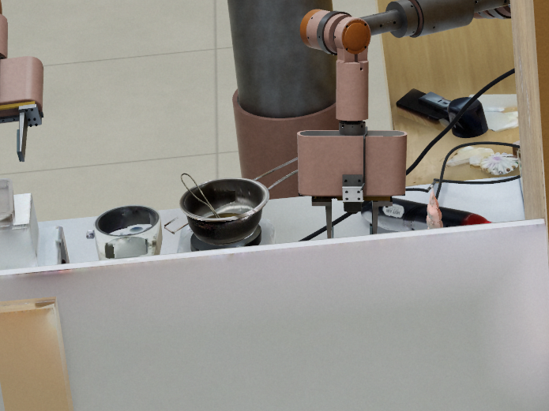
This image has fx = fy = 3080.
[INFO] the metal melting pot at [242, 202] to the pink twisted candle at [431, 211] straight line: 0.46 m
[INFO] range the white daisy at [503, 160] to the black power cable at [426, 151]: 0.23 m
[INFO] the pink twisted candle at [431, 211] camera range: 3.93 m
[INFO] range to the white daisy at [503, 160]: 4.53 m
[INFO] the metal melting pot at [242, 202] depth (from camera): 4.32 m
